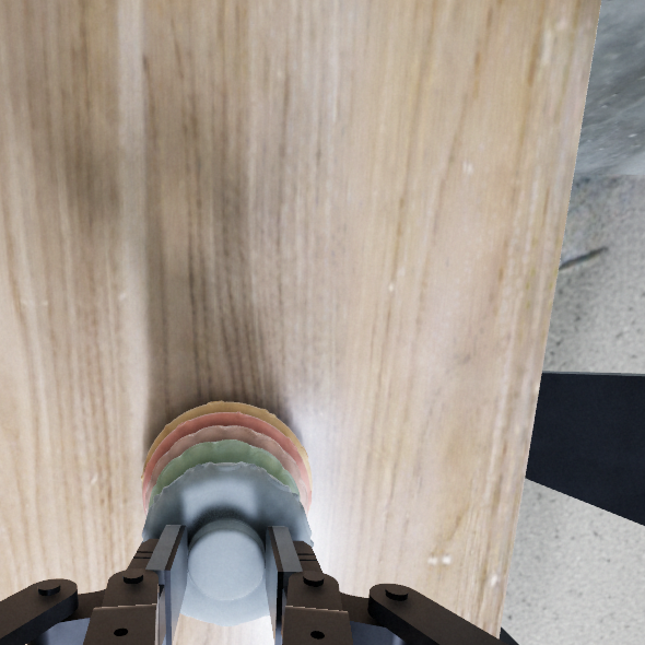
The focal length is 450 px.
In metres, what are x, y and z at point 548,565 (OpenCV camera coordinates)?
(0.576, 0.666, 1.193)

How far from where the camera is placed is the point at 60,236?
9.23 inches

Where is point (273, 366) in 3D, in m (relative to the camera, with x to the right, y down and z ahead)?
(-0.030, 0.030, 0.249)

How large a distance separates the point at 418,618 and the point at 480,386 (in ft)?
0.64

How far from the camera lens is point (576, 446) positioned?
57.0cm

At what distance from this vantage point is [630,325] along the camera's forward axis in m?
1.28

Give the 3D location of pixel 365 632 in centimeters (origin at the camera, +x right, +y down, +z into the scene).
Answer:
(1.0, 7.0, 8.8)

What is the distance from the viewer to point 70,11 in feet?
0.81

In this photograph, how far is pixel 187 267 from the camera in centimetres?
24.6

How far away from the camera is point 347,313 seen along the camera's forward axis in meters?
0.26

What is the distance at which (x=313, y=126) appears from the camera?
0.870 feet

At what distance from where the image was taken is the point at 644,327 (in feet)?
4.23

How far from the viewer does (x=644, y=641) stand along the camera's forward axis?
1.23m
